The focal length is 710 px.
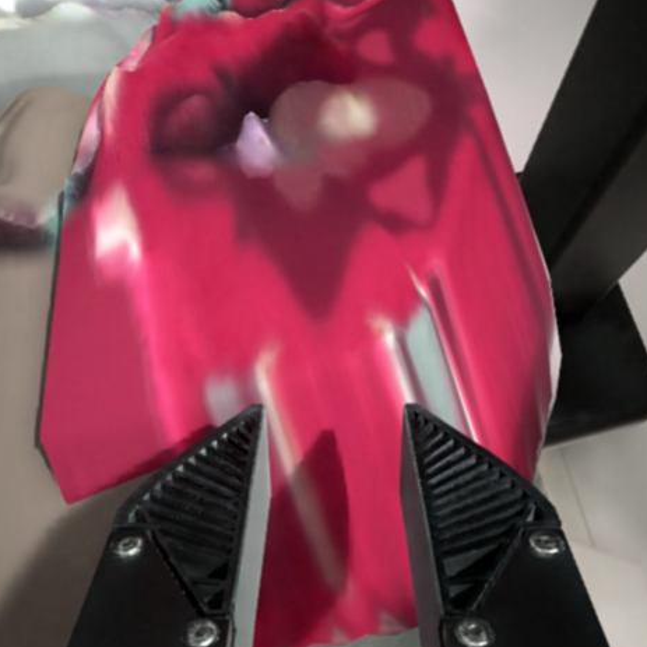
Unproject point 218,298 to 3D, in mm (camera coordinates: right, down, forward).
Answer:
(-29, -7, 196)

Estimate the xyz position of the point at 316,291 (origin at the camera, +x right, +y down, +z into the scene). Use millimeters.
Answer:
(-2, -9, 200)

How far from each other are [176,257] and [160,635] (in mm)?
113

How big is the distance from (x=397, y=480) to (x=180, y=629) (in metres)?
0.107

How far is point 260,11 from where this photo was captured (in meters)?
0.248

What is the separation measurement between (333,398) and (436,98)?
10.6cm

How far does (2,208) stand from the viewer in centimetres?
20.8

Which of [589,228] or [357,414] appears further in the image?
[589,228]

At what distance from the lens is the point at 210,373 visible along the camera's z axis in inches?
7.46

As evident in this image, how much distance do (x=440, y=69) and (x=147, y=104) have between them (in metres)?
0.097

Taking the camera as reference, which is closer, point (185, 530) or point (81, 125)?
point (185, 530)

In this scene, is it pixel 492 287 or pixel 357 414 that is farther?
pixel 492 287

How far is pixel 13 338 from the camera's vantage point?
0.642 ft

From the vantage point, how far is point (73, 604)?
0.581ft

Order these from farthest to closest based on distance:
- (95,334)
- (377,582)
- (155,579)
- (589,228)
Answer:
(589,228), (377,582), (95,334), (155,579)

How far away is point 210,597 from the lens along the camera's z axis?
117mm

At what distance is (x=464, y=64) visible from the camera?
0.785ft

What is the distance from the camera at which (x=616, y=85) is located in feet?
2.392

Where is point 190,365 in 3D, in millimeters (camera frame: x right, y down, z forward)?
(-36, 11, 189)

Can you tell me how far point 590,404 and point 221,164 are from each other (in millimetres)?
1268

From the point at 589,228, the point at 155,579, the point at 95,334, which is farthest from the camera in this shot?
the point at 589,228

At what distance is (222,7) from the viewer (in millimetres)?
246

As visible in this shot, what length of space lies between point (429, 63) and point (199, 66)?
0.250ft
